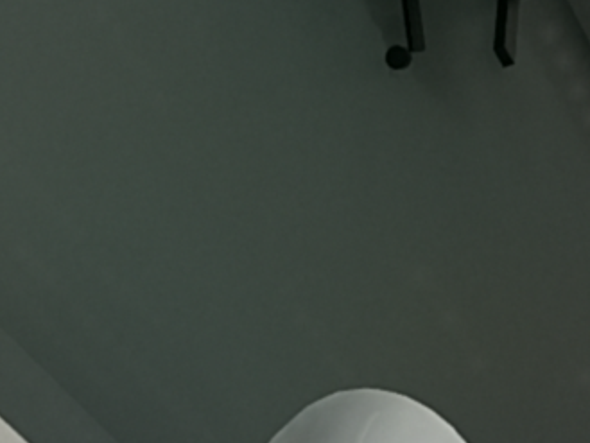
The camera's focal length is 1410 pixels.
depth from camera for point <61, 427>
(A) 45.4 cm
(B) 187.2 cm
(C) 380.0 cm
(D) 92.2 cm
(B)
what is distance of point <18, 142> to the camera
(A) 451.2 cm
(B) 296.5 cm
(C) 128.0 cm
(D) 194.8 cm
(D)
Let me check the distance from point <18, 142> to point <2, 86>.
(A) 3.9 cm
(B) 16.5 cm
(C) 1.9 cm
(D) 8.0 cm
(D)
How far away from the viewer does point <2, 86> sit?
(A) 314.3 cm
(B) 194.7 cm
(B)
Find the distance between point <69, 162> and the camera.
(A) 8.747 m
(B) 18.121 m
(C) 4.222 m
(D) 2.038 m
(D)
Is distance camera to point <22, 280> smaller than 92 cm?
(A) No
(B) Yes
(A)
